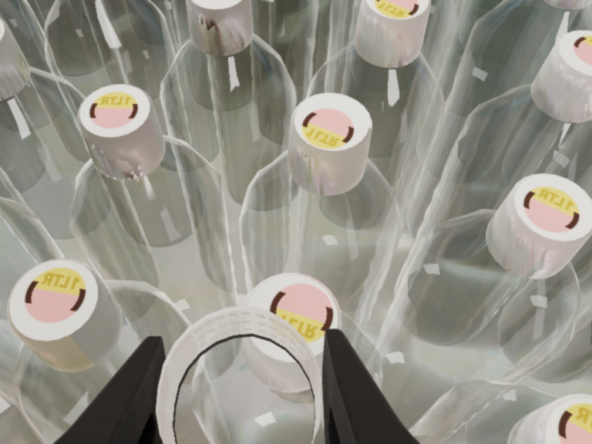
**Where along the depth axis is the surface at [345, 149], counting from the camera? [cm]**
19 cm.

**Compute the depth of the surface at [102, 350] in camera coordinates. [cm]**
18 cm.

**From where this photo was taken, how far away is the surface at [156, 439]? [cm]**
11 cm.

